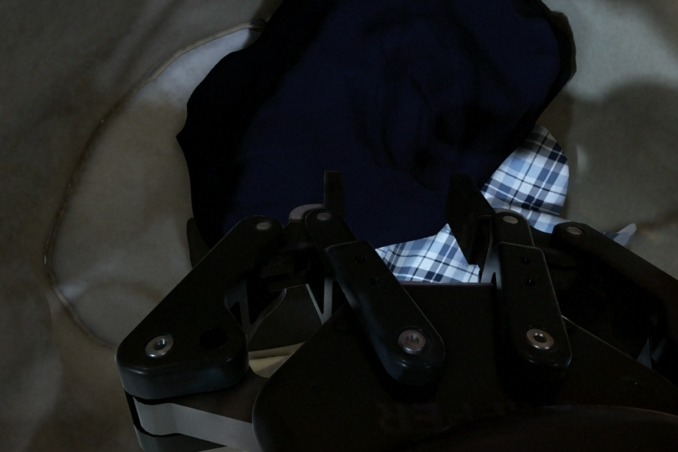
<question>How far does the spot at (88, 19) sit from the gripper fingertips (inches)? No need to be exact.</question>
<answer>around 6 in</answer>
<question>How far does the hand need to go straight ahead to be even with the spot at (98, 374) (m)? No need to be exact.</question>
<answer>around 0.12 m</answer>
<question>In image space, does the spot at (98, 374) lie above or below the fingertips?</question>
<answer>below</answer>
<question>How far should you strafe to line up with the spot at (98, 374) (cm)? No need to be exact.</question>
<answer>25 cm left</answer>
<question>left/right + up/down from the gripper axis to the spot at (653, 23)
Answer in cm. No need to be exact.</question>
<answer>13 cm right and 6 cm up</answer>
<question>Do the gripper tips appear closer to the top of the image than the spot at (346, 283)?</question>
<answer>yes</answer>
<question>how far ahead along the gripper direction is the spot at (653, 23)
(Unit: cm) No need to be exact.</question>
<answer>around 4 cm</answer>
